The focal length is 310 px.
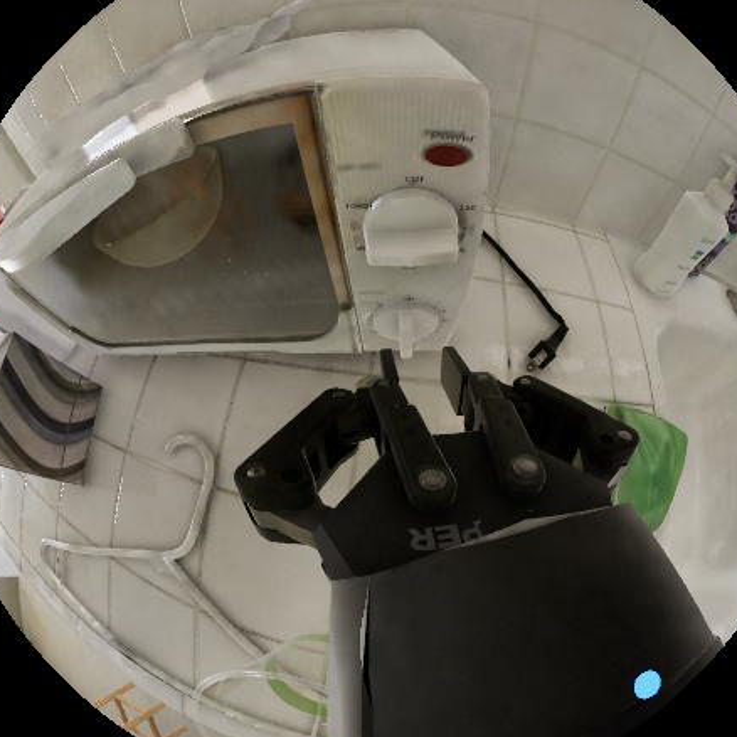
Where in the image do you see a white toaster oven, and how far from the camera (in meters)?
(233, 227), 0.119 meters

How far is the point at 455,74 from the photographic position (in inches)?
2.45

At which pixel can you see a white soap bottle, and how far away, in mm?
[672,254], 202 mm

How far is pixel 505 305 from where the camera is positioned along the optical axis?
0.262 meters

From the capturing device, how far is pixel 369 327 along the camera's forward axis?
0.196 metres

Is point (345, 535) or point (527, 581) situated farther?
point (345, 535)

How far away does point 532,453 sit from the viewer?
74 millimetres

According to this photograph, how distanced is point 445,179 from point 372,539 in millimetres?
115

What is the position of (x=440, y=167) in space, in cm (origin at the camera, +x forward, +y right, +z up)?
(9.0, 2.5, 7.1)

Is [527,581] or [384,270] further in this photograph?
[384,270]

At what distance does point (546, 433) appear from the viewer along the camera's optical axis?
0.116 metres

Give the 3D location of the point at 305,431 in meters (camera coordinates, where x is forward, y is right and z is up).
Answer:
(0.096, -0.020, -0.020)

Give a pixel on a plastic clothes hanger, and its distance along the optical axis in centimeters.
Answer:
[157,556], 18.2 centimeters

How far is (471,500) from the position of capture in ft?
0.228

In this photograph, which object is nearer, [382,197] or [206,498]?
[382,197]

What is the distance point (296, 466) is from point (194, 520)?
0.187 m

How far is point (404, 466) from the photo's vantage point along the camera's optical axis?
7.5 centimetres

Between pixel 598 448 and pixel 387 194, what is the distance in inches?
4.53

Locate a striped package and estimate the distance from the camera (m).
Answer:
[44,402], 0.172 m

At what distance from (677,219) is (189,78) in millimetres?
433

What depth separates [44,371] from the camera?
0.568 feet
